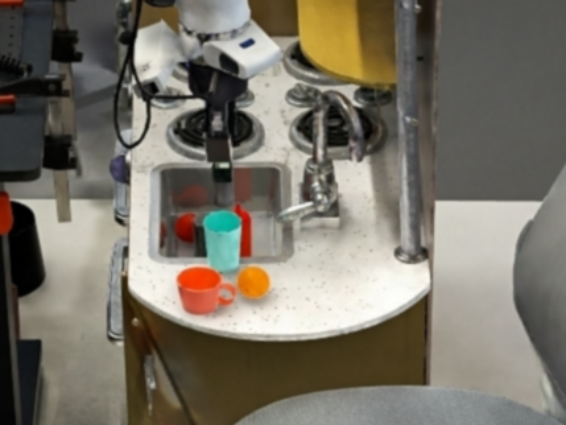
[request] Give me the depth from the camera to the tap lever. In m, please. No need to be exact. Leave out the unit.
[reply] 4.2
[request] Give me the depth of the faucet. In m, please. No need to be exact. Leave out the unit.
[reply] 4.1
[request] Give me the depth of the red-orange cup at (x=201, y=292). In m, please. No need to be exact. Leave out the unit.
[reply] 4.1
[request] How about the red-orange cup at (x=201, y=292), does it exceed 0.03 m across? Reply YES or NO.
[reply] YES
